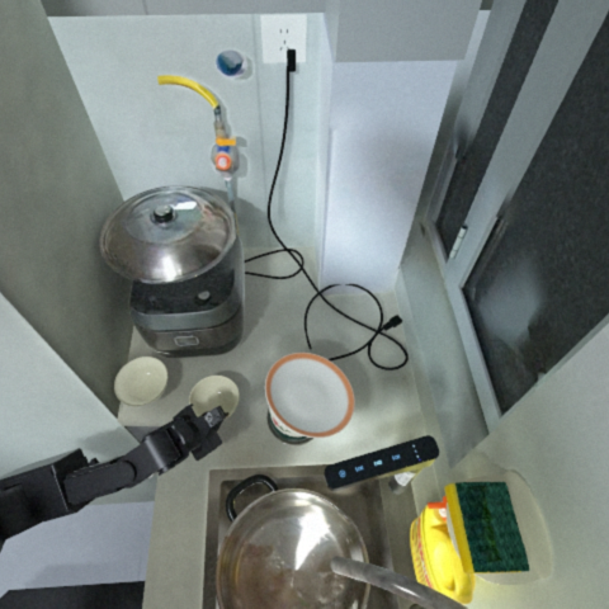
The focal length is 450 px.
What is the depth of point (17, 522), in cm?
84.2
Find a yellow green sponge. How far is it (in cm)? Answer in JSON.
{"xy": [500, 546], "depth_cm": 57.5}
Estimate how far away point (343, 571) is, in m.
0.635
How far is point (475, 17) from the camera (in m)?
0.693
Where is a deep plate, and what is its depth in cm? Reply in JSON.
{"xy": [293, 388], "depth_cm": 95.2}
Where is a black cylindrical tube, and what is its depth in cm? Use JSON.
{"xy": [423, 453], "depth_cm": 74.4}
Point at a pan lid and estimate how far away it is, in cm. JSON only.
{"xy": [184, 246], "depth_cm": 94.2}
